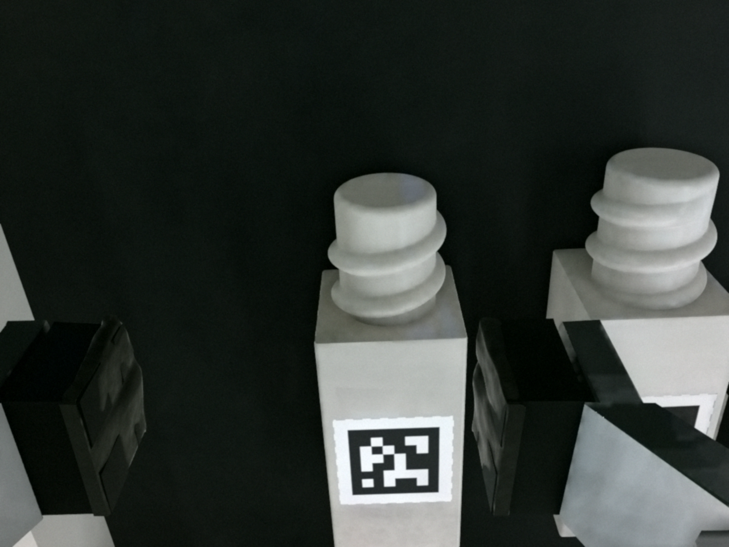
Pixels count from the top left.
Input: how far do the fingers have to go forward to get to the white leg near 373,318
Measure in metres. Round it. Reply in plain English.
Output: For the fingertips to be even with the white leg near 373,318, the arm must advance 0.04 metres.
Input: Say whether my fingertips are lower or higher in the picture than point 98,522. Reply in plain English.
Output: The fingertips are higher in the picture.
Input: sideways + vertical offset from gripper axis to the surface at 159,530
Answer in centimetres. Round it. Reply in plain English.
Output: To line the gripper up with the surface at 159,530 in its own frame, it should move 5 centimetres to the left and 11 centimetres down.
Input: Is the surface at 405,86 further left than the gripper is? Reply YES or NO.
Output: NO.
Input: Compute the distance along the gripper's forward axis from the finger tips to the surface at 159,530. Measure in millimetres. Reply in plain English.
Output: Along where the gripper points, the separation between its tips and the surface at 159,530 is 61 millimetres.
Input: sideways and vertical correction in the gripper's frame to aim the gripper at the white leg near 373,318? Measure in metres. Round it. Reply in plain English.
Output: The alignment correction needed for the white leg near 373,318 in the tool frame is 0.01 metres to the right and 0.02 metres down.
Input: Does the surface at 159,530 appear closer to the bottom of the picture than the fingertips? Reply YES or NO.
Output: YES.
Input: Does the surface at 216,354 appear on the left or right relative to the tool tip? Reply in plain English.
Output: Horizontally, the surface at 216,354 is offset from the gripper to the left.
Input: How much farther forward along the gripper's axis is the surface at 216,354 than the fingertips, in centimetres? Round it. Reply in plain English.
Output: Measured along the approach axis, the fingertips are short of the surface at 216,354 by 6 centimetres.
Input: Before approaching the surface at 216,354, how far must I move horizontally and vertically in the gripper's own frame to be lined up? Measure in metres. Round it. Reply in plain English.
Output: Aligning the claw with the surface at 216,354 in the gripper's own frame takes 0.03 metres to the left and 0.05 metres down.
